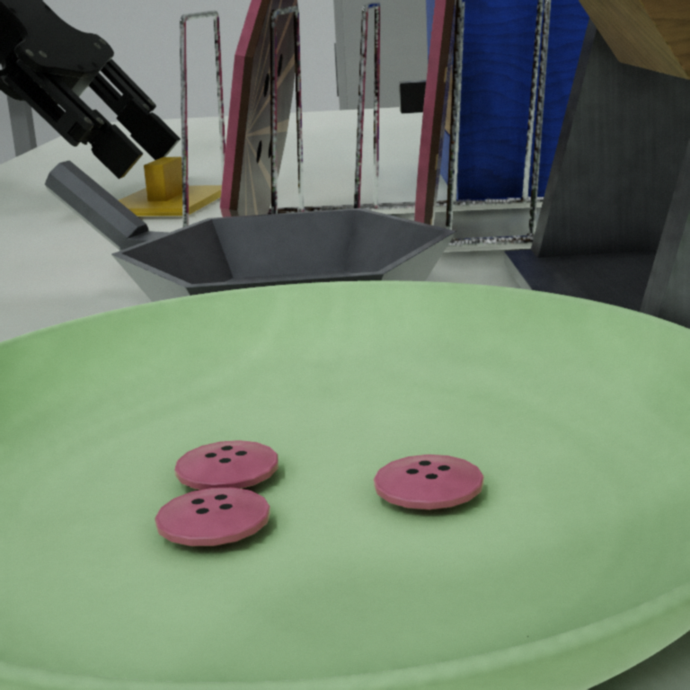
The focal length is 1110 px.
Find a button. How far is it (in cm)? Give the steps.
Position in the image: (234, 518)
Edges: (155, 517), (269, 517)
Span in pixels = 269 - 155 = 114 px
True span: about 2.3 cm
Depth = focal length * true span / span in pixels = 1110 * 2.3 / 114 = 22.4 cm
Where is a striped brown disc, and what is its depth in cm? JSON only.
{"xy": [436, 139], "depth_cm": 41.4}
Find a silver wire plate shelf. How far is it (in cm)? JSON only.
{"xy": [508, 242], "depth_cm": 44.7}
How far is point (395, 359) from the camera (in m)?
0.307
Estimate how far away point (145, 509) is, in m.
0.238
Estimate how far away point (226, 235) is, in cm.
42.1
